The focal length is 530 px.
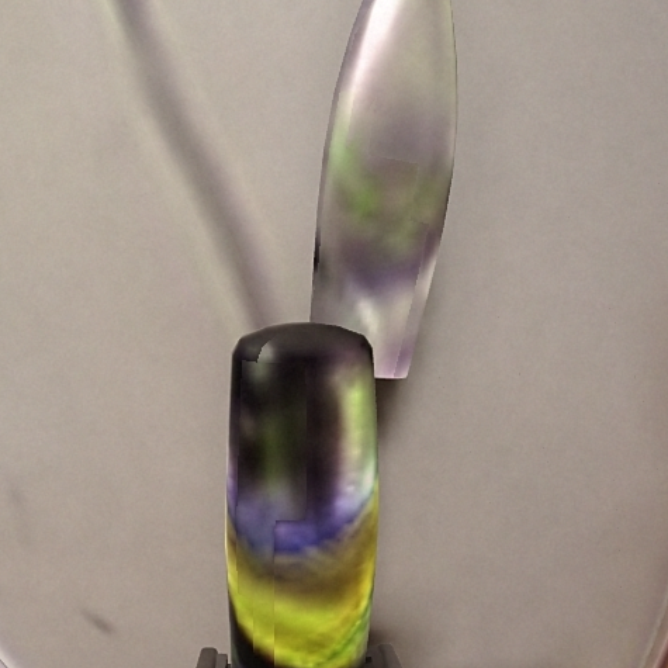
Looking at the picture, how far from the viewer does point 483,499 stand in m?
0.137

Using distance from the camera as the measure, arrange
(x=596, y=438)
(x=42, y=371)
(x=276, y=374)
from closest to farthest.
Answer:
(x=276, y=374)
(x=42, y=371)
(x=596, y=438)

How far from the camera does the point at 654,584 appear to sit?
154 mm

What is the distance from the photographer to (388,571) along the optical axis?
13.7cm

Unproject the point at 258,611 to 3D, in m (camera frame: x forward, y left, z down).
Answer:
(0.079, 0.012, 0.046)

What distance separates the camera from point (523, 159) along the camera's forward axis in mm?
123

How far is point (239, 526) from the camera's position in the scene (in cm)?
7.8

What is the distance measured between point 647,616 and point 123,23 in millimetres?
255

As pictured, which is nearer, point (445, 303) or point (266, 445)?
point (266, 445)

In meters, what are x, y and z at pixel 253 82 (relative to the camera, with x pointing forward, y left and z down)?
(0.112, 0.017, -0.058)

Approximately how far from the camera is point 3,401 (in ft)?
0.381

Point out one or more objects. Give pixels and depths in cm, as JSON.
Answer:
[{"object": "knife", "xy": [388, 83], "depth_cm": 6.6}]

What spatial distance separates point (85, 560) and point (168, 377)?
2.40 inches

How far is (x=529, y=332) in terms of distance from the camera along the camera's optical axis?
5.12 inches

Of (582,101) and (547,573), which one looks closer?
(582,101)

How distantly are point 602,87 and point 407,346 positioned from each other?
10.4 centimetres

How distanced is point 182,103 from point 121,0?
3.3 cm

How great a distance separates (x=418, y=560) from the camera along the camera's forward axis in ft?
0.451
